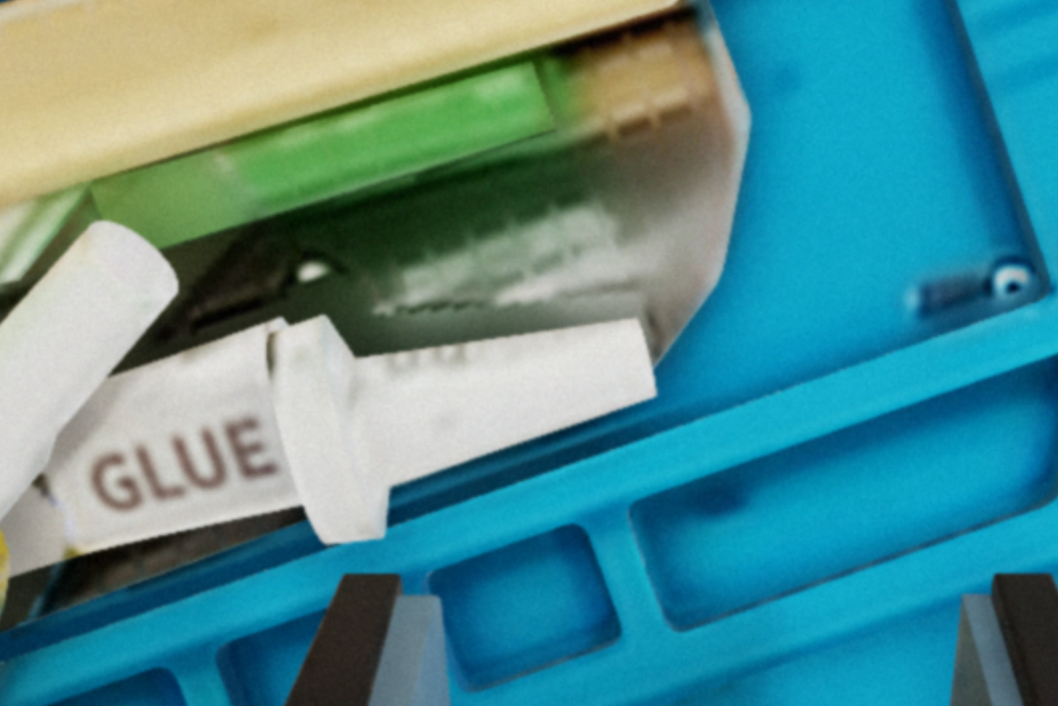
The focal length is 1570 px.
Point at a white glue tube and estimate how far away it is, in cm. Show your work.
Pixel: (171, 434)
Edge pixels: (313, 319), (336, 543)
Span in pixels = √((336 - 313)² + (543 - 319)²) = 225 px
True span ≈ 1.8 cm
Depth = focal length · true span / span in pixels = 1570 · 1.8 / 225 = 12.6 cm
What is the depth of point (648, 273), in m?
0.136
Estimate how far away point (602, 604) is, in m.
0.142
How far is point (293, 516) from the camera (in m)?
0.136
